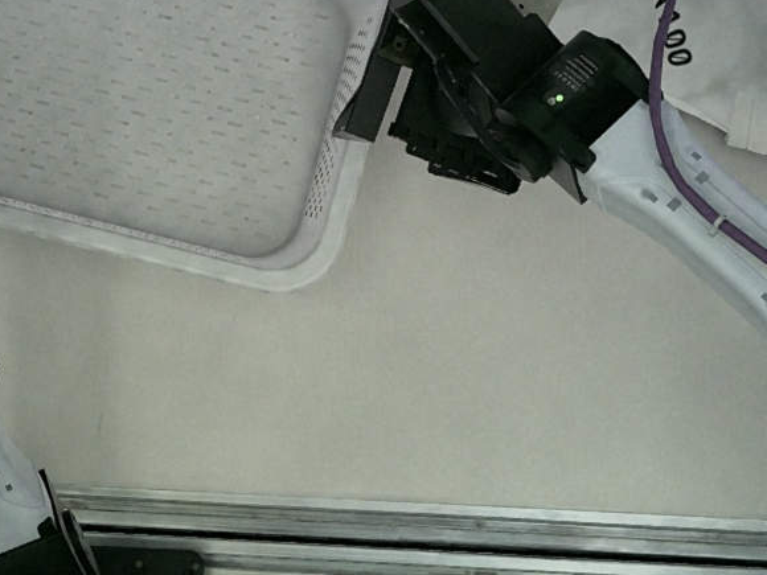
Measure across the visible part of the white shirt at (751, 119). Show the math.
Real size ≈ 3.3 cm
Endpoints: (744, 149), (756, 104)
Apparent size = √((756 − 744)² + (149 − 104)²) = 47 px
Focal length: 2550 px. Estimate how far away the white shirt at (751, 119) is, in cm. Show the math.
Depth = focal length × real size ÷ apparent size = 2550 × 3.3 ÷ 47 = 179.0 cm
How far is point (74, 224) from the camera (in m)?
1.662
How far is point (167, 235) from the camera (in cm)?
176.6
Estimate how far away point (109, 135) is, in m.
1.782
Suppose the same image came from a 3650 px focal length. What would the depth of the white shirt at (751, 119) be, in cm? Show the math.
Depth = focal length × real size ÷ apparent size = 3650 × 3.3 ÷ 47 = 256.3 cm
